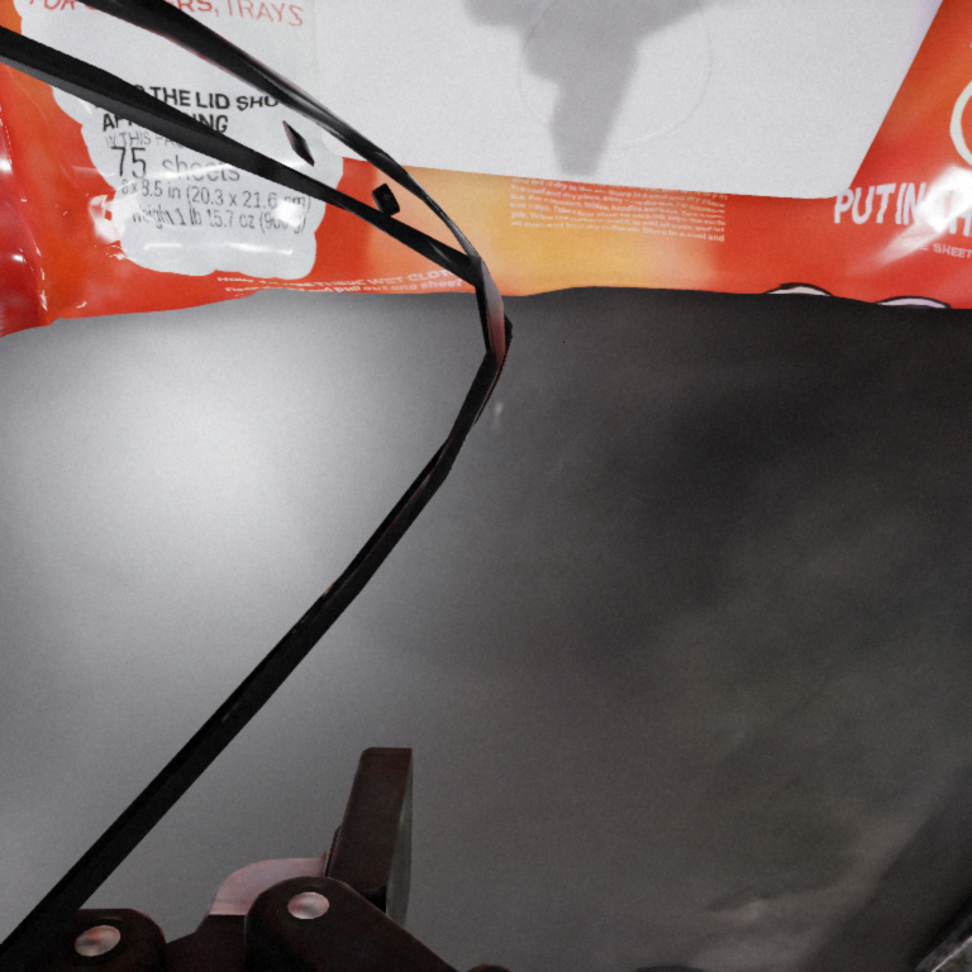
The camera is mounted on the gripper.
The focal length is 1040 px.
> How far should I advance the hand so its fingertips are level with point 923,77?
Roughly 7.0 cm.
> To center point 923,77 on the gripper's axis, what sideways and vertical motion is required?
The move is 5.5 cm right and 11.5 cm up.
> vertical distance from gripper axis to point 544,891 (gripper frame)?
Nudge it 15.2 cm down.
> Sideways distance, fingertips to point 748,762?
It's 5.9 cm right.
